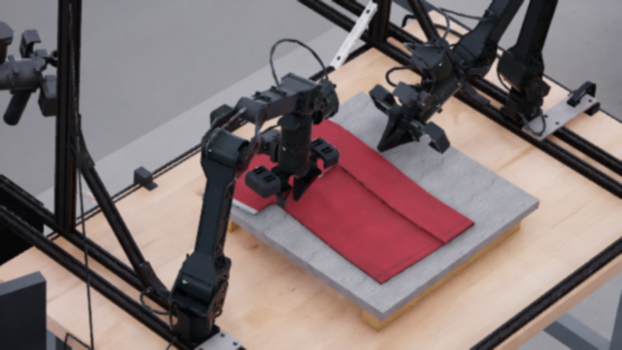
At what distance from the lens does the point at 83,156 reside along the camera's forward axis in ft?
14.152

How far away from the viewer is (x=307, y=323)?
4.346 m

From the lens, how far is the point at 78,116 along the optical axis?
4281 mm

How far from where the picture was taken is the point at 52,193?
5839 mm

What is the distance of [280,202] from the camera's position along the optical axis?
14.510 feet

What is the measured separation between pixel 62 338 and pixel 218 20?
2.235 metres

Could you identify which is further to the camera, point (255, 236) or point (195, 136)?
point (195, 136)

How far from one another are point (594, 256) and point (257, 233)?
643 millimetres

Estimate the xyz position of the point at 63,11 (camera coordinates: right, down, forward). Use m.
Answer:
(-0.424, -0.281, 4.141)

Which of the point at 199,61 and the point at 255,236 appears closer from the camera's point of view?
the point at 255,236

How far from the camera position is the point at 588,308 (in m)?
5.663

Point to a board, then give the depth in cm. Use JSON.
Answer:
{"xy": [490, 195], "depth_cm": 453.5}

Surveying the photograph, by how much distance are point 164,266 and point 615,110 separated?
2134mm

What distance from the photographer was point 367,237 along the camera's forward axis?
4413 mm

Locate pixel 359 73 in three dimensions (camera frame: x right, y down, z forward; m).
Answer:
(0.098, -0.207, 4.919)

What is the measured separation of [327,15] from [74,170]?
887 mm

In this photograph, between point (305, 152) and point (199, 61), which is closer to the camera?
point (305, 152)

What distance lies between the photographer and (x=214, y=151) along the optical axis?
4076 millimetres
